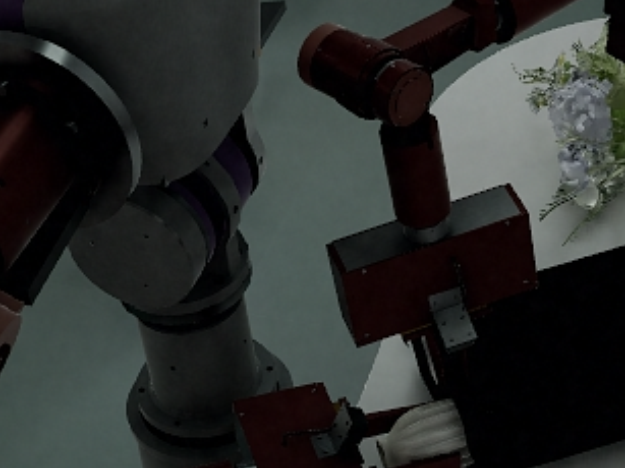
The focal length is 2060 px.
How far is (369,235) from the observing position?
168.5cm

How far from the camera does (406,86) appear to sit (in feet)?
5.16

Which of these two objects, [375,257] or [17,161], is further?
[375,257]

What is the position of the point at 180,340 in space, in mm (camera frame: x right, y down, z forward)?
(-118, 96, 1842)

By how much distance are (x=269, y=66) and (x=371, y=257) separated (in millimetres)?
1996

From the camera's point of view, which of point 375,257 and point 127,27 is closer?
point 127,27

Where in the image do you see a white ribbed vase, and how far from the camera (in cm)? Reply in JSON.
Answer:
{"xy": [402, 446], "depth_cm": 175.9}

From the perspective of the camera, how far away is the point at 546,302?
6.039ft

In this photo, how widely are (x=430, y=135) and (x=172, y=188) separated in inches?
9.77

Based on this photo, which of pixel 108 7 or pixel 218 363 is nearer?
pixel 108 7

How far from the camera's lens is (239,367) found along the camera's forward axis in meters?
1.89

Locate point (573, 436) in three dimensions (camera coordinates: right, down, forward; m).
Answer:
(0.221, 0.172, 1.756)

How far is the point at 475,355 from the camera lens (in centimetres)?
180.3

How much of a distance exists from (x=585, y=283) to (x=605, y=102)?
0.786 ft

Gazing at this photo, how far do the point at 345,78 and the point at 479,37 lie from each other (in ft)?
0.45

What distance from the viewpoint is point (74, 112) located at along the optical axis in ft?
4.96

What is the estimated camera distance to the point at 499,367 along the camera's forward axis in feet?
5.87

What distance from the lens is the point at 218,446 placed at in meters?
1.90
